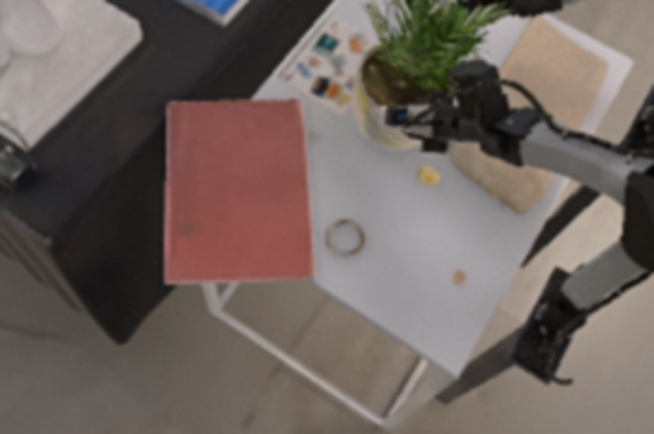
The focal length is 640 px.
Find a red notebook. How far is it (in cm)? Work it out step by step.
Position in the image: (237, 182)
Edge pixels: (166, 193), (308, 189)
Size in pixels = √((308 - 166)² + (193 - 189)²) = 142 px
Actual size ≈ 25.9 cm
Distance = focal length · actual size / size in pixels = 640 · 25.9 / 142 = 116.7 cm
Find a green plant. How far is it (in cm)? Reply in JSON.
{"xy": [399, 78], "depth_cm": 117.5}
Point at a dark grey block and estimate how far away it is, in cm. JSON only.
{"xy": [10, 160], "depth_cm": 116.4}
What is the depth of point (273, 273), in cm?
113.4
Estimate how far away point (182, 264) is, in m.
1.12
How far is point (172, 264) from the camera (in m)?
1.12
